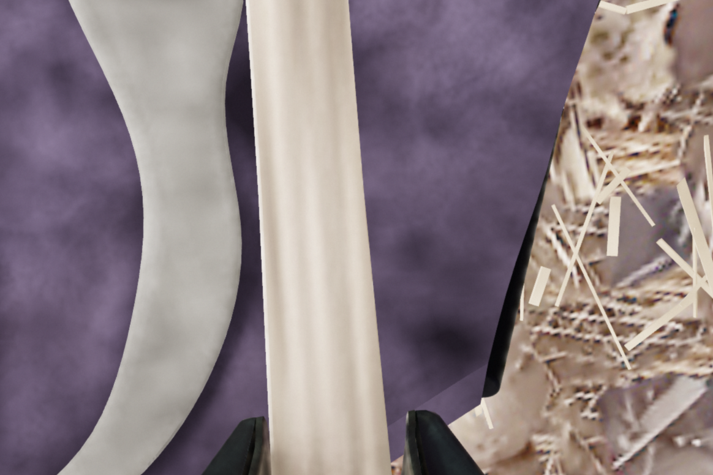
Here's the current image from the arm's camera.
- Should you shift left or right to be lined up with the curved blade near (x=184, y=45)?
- left
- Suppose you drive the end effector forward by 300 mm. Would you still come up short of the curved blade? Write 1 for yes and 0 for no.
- 0
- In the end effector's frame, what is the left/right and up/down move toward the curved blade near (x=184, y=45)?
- 37 mm left; 24 mm up
